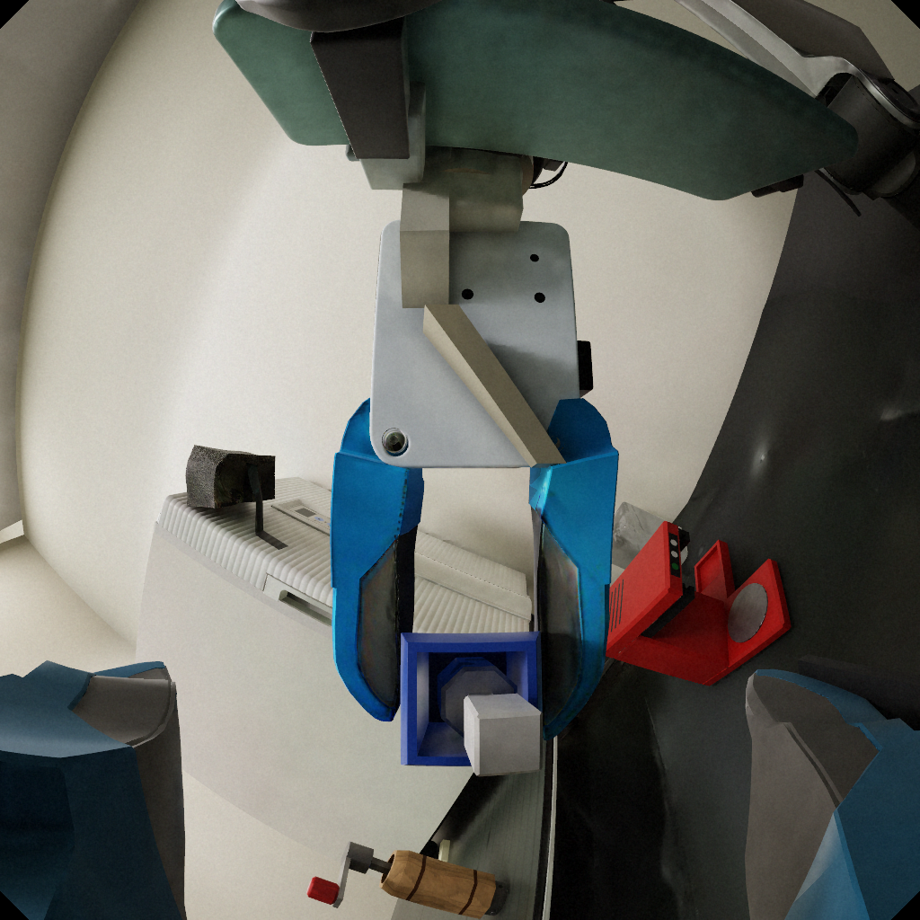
* **the coffee maker at pixel x=647, y=601 approach depth from the jaw tips:** 26.1cm
* **the point at x=764, y=641 approach depth from the jaw tips:** 24.3cm
* **the crank at pixel x=355, y=861 approach depth from the jaw tips:** 18.1cm
* **the blue square box at pixel x=483, y=697 approach depth from the jaw tips:** 3.1cm
* **the grinder at pixel x=452, y=879 approach depth from the jaw tips:** 18.1cm
* **the point at x=367, y=645 approach depth from the jaw tips:** 5.8cm
